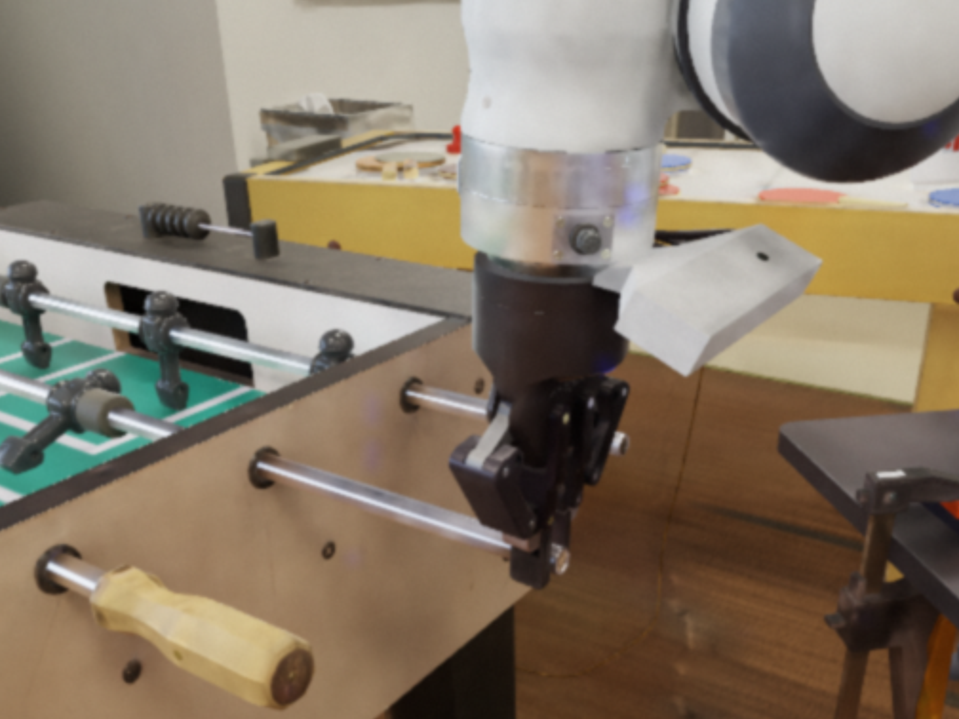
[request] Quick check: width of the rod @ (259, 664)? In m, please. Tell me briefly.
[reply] That'd be about 0.029 meters.
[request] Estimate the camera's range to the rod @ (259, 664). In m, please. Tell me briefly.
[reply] 0.446 meters or so.
